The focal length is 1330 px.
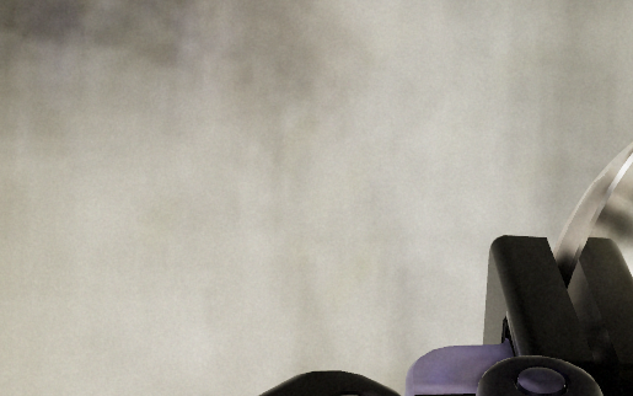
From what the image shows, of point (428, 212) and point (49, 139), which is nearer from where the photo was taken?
point (49, 139)

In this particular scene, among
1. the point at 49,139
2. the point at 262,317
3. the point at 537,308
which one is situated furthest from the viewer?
the point at 262,317

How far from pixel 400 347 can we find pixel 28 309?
0.070 m

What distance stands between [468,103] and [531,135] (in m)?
0.015

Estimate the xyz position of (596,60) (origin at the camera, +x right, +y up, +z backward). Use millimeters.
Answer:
(52, 26, -247)

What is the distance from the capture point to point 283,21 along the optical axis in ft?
0.747

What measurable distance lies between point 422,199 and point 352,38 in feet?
0.111

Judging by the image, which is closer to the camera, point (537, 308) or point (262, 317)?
point (537, 308)

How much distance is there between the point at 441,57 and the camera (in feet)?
0.781

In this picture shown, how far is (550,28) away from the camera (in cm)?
24.2

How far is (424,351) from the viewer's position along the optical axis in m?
0.255

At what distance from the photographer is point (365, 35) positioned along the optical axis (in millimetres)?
233

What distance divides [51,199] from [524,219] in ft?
0.292

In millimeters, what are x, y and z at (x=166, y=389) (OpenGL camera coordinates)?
(-27, -35, -243)

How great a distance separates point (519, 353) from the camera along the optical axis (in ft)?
0.462

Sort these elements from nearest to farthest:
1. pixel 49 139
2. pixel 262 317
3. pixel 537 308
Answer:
pixel 537 308, pixel 49 139, pixel 262 317

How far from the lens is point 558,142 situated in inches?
9.83

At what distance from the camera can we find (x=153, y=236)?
23.3cm

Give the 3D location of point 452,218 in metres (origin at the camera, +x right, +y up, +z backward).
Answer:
(0.026, -0.004, -0.248)

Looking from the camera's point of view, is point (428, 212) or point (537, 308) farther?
point (428, 212)

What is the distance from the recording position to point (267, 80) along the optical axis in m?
0.230

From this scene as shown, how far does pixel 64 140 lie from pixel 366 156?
54mm

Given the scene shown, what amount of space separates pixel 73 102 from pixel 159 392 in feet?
0.186
